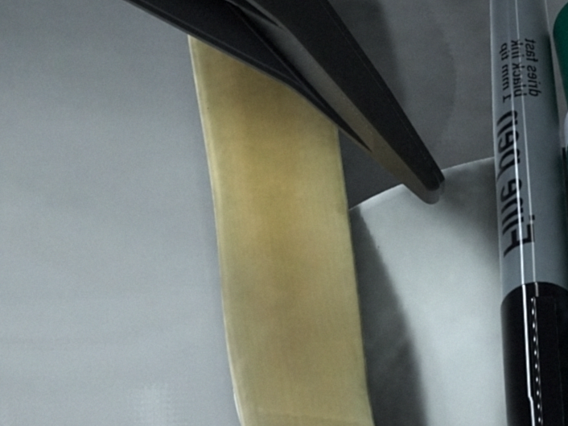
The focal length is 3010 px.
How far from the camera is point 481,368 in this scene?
47.0 cm

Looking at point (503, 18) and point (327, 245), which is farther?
point (503, 18)

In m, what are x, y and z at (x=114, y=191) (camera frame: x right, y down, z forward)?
(-0.030, -0.004, 0.533)

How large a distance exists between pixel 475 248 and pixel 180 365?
5.2 cm

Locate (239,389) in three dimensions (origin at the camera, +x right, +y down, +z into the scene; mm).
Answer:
(-7, 26, 438)

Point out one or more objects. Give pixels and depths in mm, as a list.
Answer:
- gray black pen [523,110]: 491 mm

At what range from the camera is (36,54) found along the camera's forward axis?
57.6 cm

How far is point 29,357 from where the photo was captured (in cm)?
49.1

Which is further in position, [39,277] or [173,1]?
[39,277]

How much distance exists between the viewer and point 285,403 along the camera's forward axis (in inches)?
17.09

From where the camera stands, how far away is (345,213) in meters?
0.477

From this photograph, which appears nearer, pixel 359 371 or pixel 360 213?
pixel 359 371

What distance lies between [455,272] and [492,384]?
0.027 m

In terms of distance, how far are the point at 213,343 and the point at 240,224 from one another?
0.026 meters

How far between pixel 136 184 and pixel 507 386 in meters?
0.111

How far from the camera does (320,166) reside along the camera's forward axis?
1.604 ft

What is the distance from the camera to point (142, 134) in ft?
1.802

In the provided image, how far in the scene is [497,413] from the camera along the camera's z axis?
0.461 m
